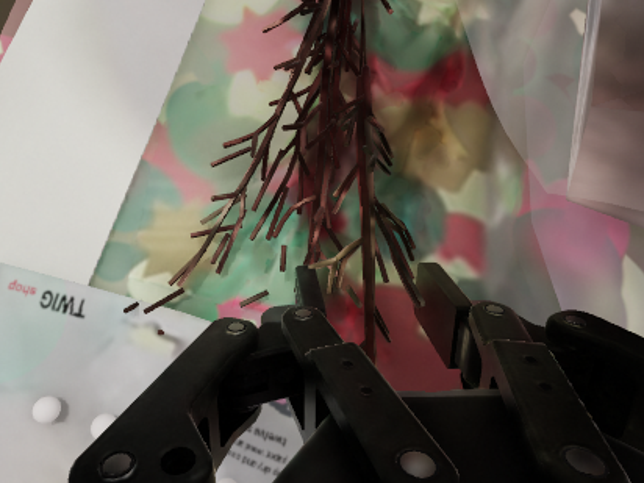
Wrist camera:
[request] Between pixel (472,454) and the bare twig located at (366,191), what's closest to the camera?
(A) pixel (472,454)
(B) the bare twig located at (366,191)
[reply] (A)
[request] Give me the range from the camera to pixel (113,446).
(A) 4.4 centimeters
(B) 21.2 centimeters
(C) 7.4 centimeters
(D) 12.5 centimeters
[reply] (C)
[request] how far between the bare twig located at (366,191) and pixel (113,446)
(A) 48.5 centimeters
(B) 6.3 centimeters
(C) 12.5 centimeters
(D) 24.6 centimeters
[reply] (C)
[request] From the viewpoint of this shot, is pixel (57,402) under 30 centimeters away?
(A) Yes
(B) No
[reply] (A)
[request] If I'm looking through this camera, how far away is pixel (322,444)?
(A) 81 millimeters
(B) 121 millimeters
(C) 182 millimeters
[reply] (A)
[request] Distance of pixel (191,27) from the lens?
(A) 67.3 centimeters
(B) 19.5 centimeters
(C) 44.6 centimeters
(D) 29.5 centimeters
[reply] (B)
